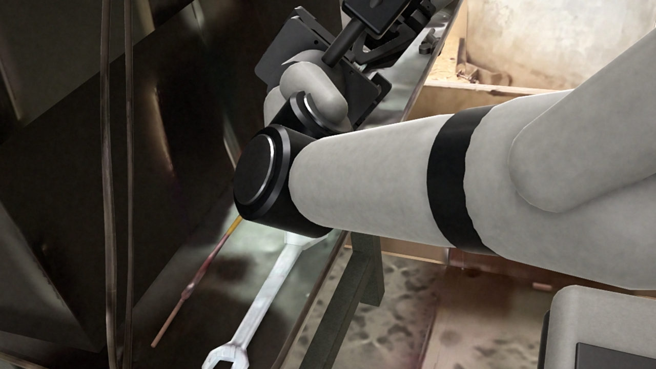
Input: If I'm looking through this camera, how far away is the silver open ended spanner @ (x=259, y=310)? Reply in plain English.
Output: Roughly 0.457 meters from the viewpoint.
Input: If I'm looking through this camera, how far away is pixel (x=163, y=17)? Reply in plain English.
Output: Roughly 0.439 meters from the viewpoint.
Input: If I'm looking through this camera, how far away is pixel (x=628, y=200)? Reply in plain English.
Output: Roughly 0.165 meters from the viewpoint.
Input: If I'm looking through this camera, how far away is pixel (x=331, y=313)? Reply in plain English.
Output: Roughly 1.001 meters from the viewpoint.
